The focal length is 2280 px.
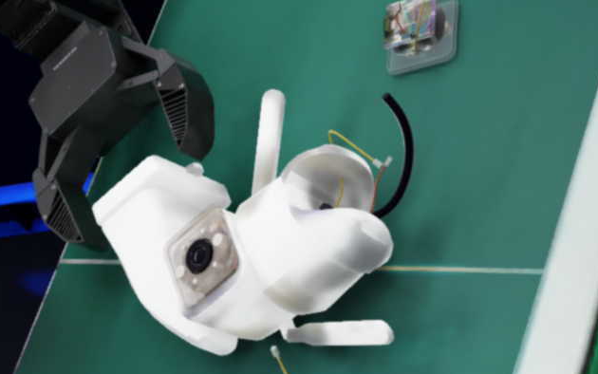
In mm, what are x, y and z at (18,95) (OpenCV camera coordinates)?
(-277, -91, 2245)

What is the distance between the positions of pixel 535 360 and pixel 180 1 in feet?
1.598

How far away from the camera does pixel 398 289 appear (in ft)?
4.748

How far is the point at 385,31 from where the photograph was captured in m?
1.546

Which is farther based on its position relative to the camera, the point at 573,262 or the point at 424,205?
the point at 424,205

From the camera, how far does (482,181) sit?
4.794 feet

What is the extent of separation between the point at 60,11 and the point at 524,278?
15.49 inches

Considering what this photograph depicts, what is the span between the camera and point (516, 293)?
1.397 metres

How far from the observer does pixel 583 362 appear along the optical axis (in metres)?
1.339

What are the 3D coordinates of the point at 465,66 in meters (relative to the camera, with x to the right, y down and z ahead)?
(0.111, -0.080, 1.525)

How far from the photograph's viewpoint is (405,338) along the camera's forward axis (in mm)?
1422

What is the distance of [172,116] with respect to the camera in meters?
1.510

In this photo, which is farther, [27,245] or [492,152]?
[27,245]

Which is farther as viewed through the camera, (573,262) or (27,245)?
(27,245)

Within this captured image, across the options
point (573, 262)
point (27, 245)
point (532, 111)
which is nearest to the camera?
point (573, 262)

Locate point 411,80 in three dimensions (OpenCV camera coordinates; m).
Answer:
(0.076, -0.072, 1.543)

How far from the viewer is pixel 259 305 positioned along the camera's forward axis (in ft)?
4.693

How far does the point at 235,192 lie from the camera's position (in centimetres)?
157.0

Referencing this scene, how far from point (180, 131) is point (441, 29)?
0.631 feet

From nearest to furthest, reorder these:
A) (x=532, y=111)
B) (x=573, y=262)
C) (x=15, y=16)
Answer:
(x=573, y=262) < (x=532, y=111) < (x=15, y=16)

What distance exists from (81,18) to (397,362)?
1.179 feet

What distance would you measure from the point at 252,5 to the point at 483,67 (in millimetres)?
225

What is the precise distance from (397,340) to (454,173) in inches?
4.86
